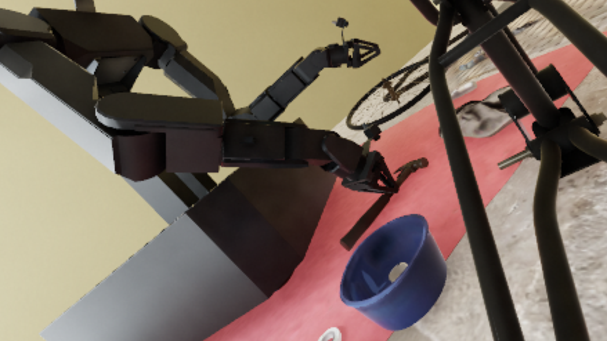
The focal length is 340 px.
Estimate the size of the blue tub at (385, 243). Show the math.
True size ≈ 11.9 cm
Opposite edges: (360, 311), (434, 238)
Size in the image = √((434 − 360)² + (311 − 238)²) = 104 px
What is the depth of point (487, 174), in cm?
52.6
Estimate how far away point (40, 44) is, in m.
0.587
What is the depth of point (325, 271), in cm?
63.7
